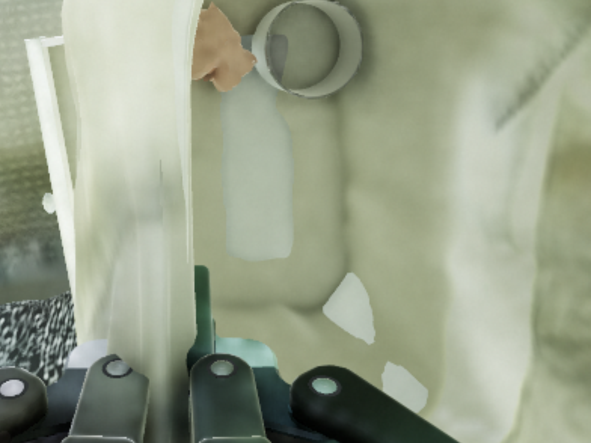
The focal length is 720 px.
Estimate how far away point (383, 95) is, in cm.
37.3
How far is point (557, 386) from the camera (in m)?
0.248
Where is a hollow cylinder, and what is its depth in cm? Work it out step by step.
Position in the image: (353, 50)
Edge pixels: (252, 48), (363, 48)
Apparent size = 363 − 252 = 111 px
Real size ≈ 6.1 cm
Distance = focal length × real size / apparent size = 720 × 6.1 / 111 = 39.6 cm
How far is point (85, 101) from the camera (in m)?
0.140
